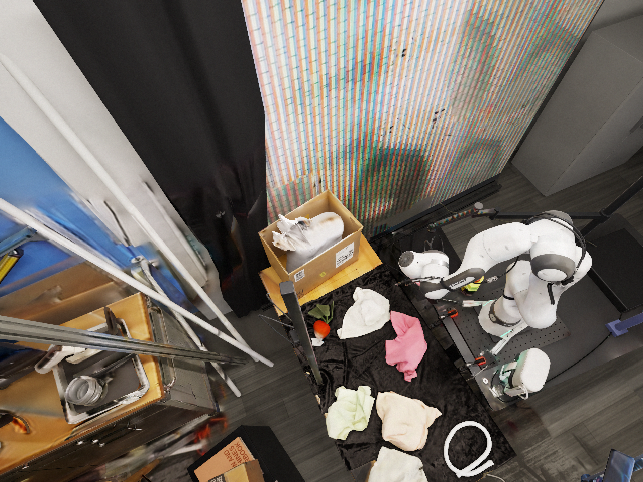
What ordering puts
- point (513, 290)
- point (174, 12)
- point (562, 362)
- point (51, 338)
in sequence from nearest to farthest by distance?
point (174, 12), point (51, 338), point (513, 290), point (562, 362)

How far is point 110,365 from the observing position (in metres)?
1.36

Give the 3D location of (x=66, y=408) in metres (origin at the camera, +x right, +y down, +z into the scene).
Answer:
(-0.967, 0.636, 1.298)

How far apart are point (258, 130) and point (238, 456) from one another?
1.50 m

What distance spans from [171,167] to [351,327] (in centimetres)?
100.8

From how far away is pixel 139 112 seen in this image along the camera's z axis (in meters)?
0.99

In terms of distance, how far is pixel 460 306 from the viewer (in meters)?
1.62

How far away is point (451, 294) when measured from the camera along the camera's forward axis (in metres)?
1.67

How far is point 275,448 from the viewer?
1.99 metres

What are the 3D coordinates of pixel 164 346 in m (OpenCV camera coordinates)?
(-0.669, 0.450, 1.455)

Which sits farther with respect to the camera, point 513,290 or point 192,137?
point 513,290

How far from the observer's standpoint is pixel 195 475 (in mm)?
1687

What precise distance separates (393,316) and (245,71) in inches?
45.95

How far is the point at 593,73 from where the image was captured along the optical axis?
7.355 feet

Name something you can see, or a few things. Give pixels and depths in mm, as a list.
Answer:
- white cloth (372, 304): 1541 mm
- peach cloth (400, 421): 1332 mm
- metal rail (109, 342): 1128 mm

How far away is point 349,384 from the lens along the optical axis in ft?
4.82

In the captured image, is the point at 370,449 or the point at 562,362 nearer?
the point at 370,449

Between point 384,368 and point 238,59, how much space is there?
131.4 cm
